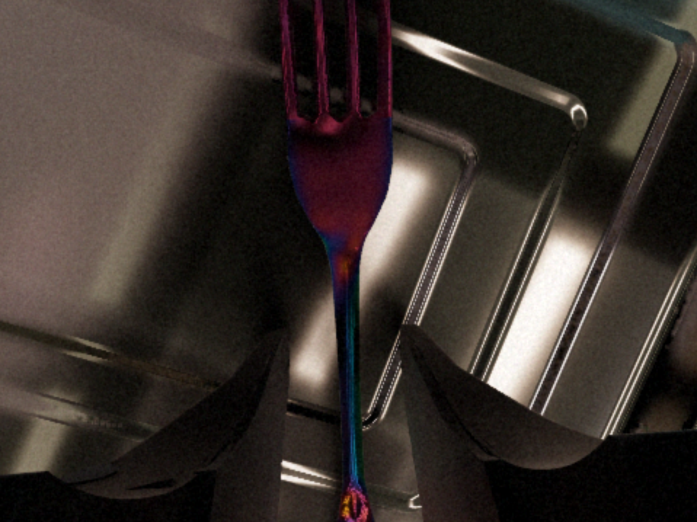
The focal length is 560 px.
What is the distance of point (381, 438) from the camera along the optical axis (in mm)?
165

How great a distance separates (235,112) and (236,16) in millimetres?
23

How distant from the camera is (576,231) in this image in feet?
0.491

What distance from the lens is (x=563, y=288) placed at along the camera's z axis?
15.4cm

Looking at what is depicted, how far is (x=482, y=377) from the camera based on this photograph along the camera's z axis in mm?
160

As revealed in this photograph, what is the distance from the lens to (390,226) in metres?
0.149

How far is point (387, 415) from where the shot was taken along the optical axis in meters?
0.164

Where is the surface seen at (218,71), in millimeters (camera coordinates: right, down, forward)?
(-32, -47, 139)

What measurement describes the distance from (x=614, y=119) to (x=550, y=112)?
0.017 meters

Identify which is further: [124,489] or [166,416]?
[166,416]

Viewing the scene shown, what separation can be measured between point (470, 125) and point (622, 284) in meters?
0.064

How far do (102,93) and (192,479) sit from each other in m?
0.108

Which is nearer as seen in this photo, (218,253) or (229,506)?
(229,506)

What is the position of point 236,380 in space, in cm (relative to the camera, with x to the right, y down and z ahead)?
(-2.1, 2.2, 11.0)

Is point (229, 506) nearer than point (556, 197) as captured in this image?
Yes

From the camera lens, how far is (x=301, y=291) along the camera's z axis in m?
0.153

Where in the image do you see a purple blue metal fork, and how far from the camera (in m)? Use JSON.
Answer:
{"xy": [355, 147], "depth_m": 0.141}

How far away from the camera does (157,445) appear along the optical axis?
0.083 metres
